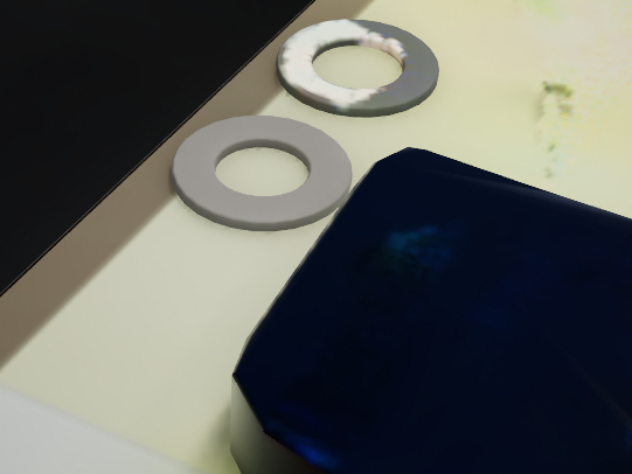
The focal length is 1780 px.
closer one? the spot at column 547, row 451 / the spot at column 57, row 287
Answer: The spot at column 547, row 451.
Work out how far the spot at column 36, row 195 is from the camera's viewpoint. A rough figure will do. Say it as you would aloud.
Answer: One hundred seventy-eight centimetres.
What distance separates the grey ring seen at column 326, row 183 from the camera? A rough figure will do. Say it as you would aloud.
Answer: Fifty-seven centimetres.
How far away from the viewer does the spot at column 240, row 433 sit? A rough figure will do. Say it as you would aloud.
Answer: Forty-seven centimetres.
What's the straight distance from the spot at column 209, row 376 over to the grey ring seen at column 326, row 183? A rough figure will do. Say it as you would aloud.
Answer: Nine centimetres.
Distance of the spot at column 311, row 40 relative to the spot at column 547, row 451? A rough figure will do. Say it as you would aloud.
Answer: Twenty-three centimetres.
